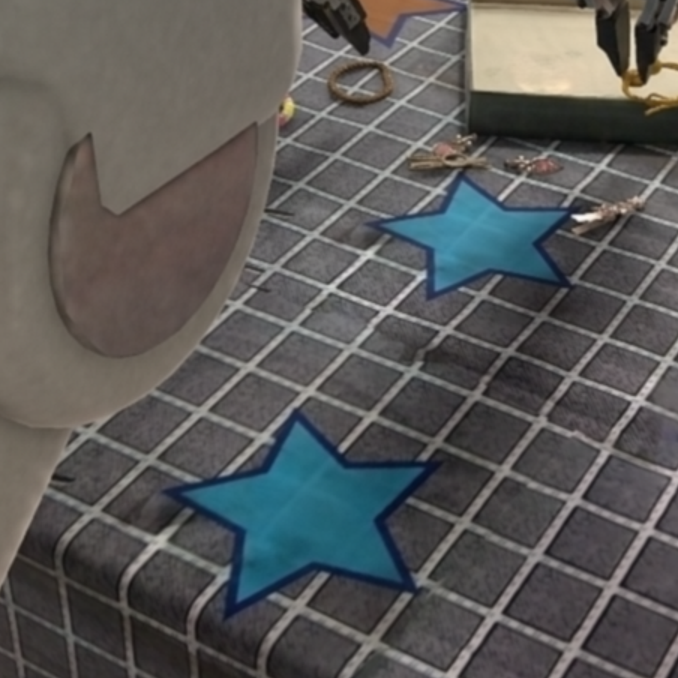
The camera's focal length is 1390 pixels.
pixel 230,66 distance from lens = 41 centimetres.
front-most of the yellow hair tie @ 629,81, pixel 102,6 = Pixel 102,6.
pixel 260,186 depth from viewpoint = 47 centimetres.
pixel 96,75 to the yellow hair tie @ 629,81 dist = 58 centimetres.
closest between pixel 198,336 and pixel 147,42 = Pixel 147,42.
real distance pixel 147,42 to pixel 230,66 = 4 centimetres.
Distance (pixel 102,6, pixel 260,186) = 12 centimetres.
